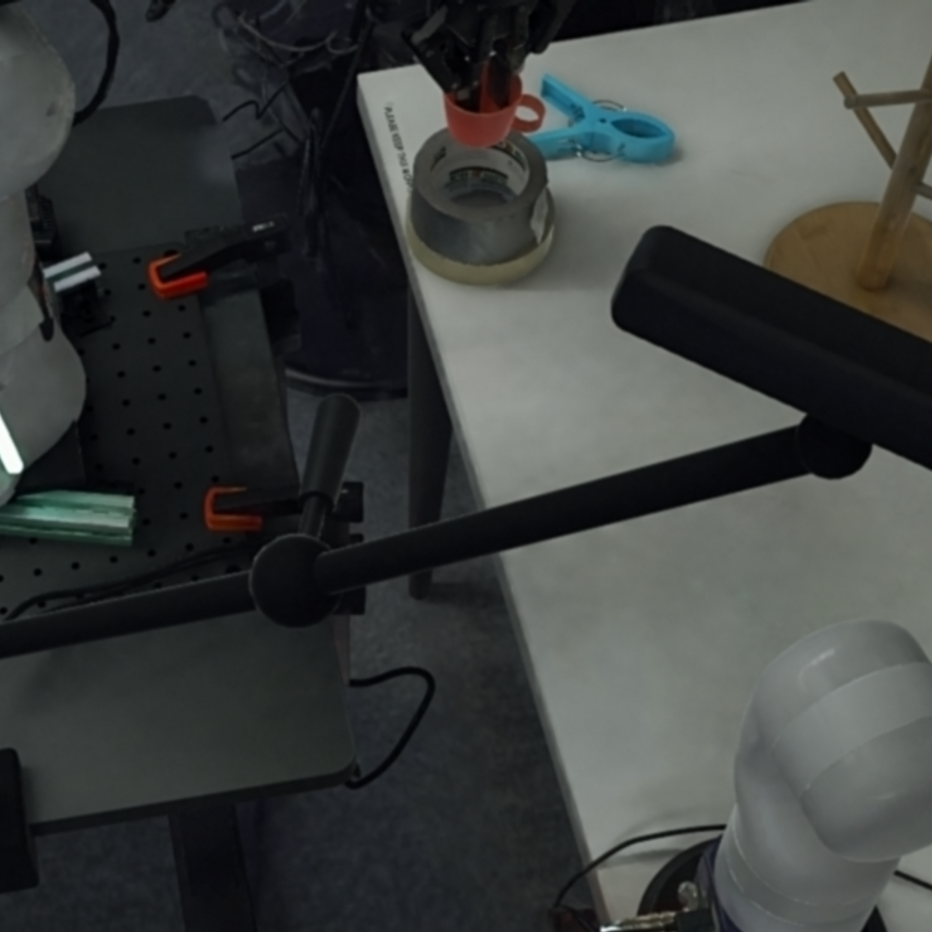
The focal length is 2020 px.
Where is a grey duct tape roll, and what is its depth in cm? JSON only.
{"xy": [510, 234], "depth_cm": 153.0}
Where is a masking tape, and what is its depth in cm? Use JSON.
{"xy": [471, 274], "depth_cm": 156.0}
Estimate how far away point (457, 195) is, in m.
1.618
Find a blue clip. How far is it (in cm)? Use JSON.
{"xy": [605, 129], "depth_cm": 162.2}
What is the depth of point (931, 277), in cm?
154.3
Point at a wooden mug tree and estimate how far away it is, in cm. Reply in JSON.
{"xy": [829, 246], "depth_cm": 156.3}
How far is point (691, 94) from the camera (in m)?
1.669
